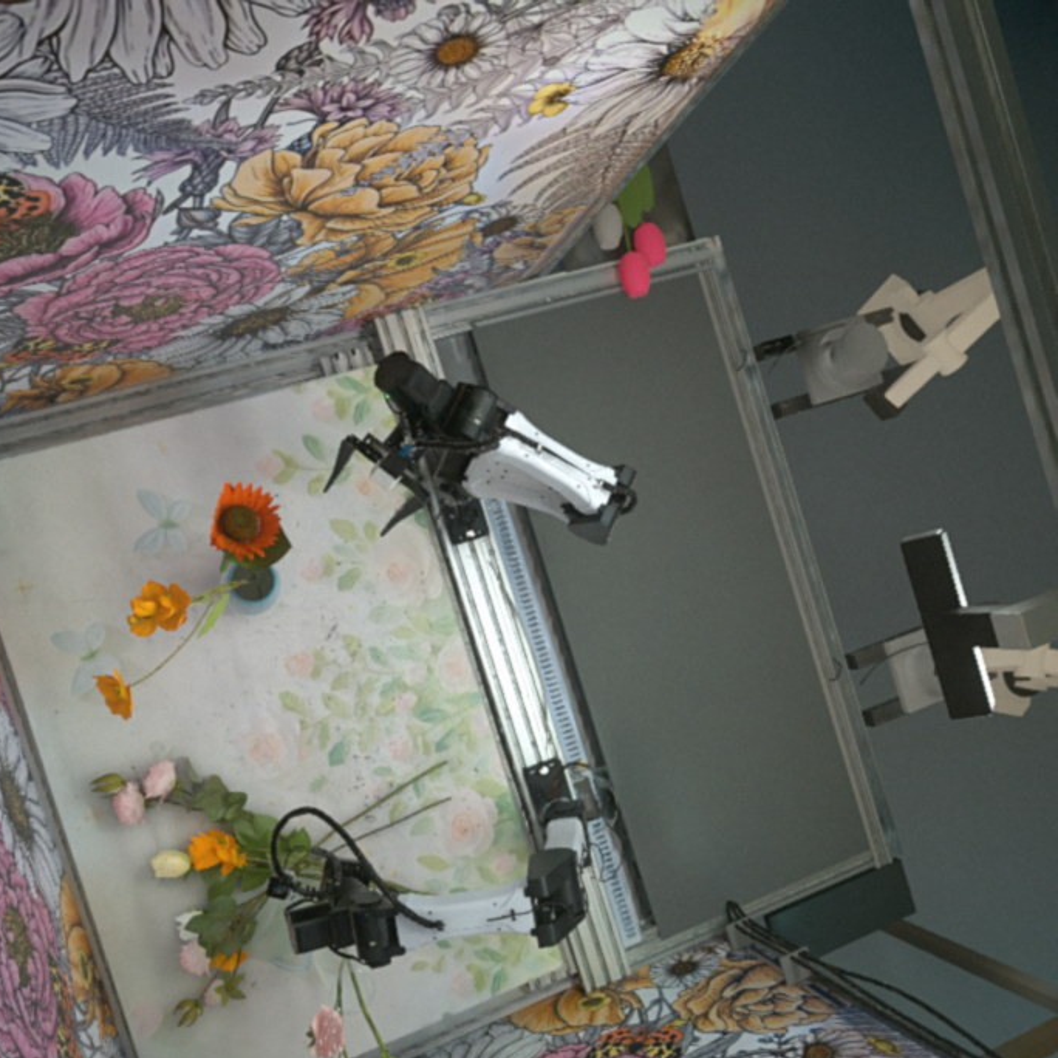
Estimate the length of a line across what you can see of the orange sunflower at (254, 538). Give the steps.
True size ~ 10.0 cm
Endpoints: (213, 515), (284, 556)
Size in pixels = sqrt((284 - 213)**2 + (556 - 515)**2) = 82 px
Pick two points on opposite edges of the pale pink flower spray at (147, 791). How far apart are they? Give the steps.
True size ~ 23.1 cm
Endpoints: (91, 791), (245, 793)
Size in pixels = sqrt((245 - 91)**2 + (793 - 791)**2) = 154 px
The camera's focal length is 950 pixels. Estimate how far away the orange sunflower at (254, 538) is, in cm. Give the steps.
Depth = focal length * true size / size in pixels = 950 * 10.0 / 82 = 115.9 cm
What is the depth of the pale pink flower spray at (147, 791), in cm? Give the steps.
Depth = focal length * true size / size in pixels = 950 * 23.1 / 154 = 142.5 cm
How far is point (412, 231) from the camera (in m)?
1.291
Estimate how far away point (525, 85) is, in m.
0.981
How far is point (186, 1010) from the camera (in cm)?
148.3
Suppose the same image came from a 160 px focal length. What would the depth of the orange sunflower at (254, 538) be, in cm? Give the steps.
Depth = focal length * true size / size in pixels = 160 * 10.0 / 82 = 19.5 cm
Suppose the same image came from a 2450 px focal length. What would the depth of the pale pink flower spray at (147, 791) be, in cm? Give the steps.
Depth = focal length * true size / size in pixels = 2450 * 23.1 / 154 = 367.5 cm
